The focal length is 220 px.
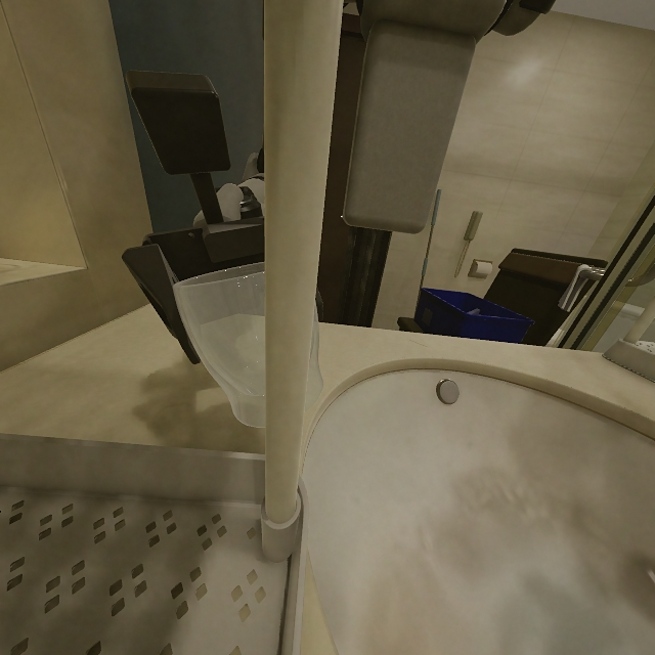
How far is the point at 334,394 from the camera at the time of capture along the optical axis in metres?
0.259

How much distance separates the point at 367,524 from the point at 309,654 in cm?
17.7

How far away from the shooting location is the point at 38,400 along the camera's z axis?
0.633ft

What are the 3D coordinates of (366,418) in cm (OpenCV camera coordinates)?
(5.4, 12.5, 30.9)

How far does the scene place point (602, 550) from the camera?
256 millimetres

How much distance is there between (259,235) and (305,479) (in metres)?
0.218

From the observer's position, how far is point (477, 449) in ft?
1.066

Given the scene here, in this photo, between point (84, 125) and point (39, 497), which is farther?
point (84, 125)

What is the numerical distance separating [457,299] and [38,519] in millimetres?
1636

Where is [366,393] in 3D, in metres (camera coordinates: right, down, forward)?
(0.055, 0.093, 0.316)

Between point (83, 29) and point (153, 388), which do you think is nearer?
point (153, 388)

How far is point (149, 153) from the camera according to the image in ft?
1.246

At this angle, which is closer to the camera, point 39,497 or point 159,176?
point 39,497

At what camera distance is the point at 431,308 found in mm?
1233

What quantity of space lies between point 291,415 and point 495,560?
34.8cm

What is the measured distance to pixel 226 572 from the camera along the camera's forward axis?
4.46 inches

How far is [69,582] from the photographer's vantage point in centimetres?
10.4
